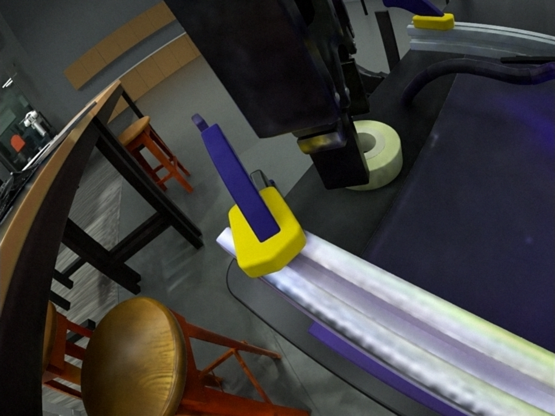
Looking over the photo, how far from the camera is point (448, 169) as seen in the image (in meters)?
0.122

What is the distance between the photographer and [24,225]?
32.2cm

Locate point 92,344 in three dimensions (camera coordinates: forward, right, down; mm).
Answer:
(484, -436, 323)

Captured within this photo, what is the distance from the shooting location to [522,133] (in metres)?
0.111

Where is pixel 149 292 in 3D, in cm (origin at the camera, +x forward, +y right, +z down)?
(145.9, -76.4, 50.8)

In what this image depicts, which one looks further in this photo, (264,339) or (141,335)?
(264,339)

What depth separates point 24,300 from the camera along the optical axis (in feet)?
0.858

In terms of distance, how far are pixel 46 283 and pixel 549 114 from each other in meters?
0.634

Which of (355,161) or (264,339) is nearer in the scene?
(355,161)

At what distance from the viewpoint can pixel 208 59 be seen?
0.064 meters

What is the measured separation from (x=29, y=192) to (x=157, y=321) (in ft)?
1.199

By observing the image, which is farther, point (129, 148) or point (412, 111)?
point (129, 148)

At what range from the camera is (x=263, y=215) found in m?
0.100

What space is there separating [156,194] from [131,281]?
59.7 cm

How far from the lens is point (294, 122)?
7.5 cm

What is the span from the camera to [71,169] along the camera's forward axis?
2.014 feet

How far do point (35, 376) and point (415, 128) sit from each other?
0.487 metres

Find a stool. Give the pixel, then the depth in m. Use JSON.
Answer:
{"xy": [150, 345], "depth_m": 0.430}
